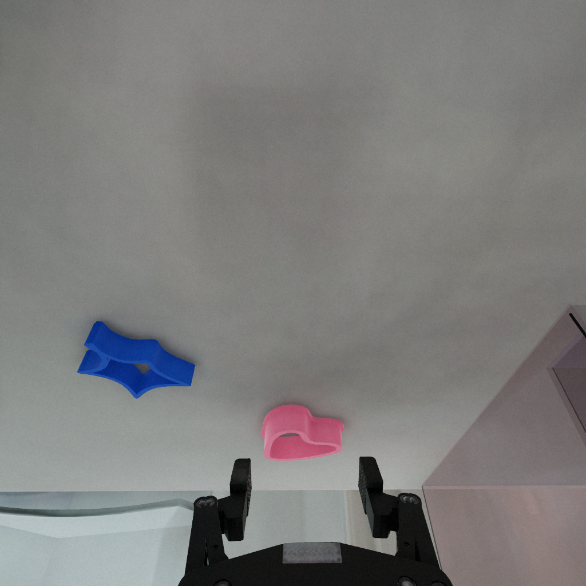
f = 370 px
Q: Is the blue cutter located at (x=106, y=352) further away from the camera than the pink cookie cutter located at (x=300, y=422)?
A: No
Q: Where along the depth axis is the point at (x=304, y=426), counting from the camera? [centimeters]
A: 20.2 centimeters
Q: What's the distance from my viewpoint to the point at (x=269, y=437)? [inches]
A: 8.1 inches
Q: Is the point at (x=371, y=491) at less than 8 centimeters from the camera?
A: No
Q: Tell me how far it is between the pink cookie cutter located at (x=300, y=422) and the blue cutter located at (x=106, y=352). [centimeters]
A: 10.6 centimeters
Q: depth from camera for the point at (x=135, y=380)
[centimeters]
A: 17.4 centimeters
